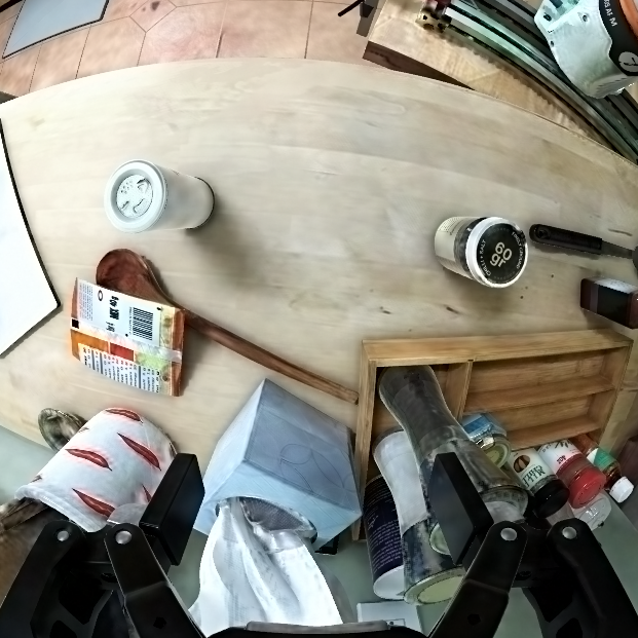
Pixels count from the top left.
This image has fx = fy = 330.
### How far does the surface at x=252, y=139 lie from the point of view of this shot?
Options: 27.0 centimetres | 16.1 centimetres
27.0 centimetres

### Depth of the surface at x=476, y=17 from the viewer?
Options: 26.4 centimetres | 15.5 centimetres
26.4 centimetres

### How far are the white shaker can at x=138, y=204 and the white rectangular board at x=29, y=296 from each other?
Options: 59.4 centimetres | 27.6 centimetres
27.6 centimetres

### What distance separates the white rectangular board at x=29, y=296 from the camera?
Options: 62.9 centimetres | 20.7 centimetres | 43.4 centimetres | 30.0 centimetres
30.0 centimetres

